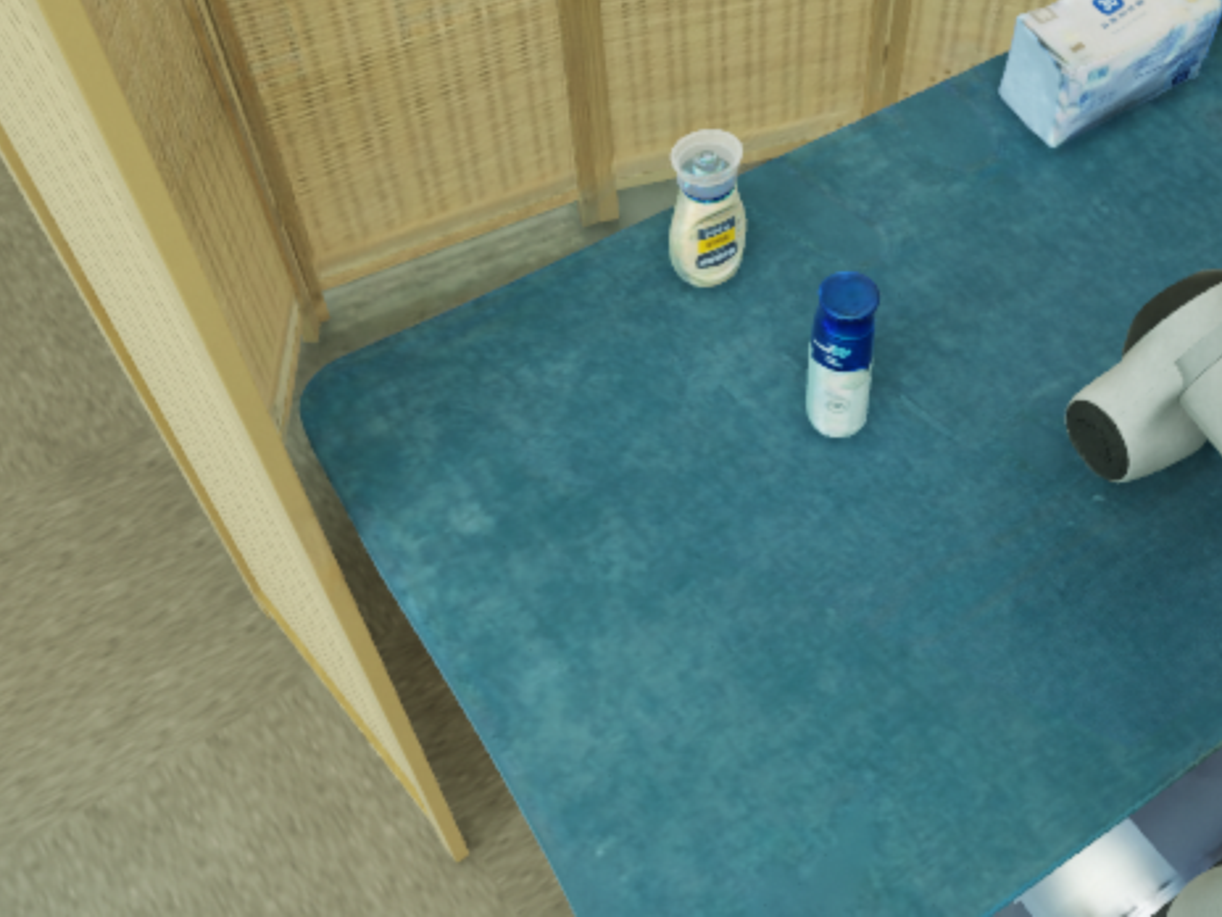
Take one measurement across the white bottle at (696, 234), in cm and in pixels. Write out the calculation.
Real span ≈ 7.2 cm
Edge pixels: (668, 234), (745, 234)
Span in pixels = 745 − 668 = 77 px
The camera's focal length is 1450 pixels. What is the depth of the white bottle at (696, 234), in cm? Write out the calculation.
Distance from the camera = focal length × real span / span in pixels = 1450 × 7.2 / 77 = 135.6 cm
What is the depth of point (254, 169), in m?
1.932
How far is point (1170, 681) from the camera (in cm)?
115.7
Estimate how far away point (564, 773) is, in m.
1.083
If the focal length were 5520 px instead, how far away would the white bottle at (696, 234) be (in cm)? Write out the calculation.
Distance from the camera = focal length × real span / span in pixels = 5520 × 7.2 / 77 = 516.2 cm
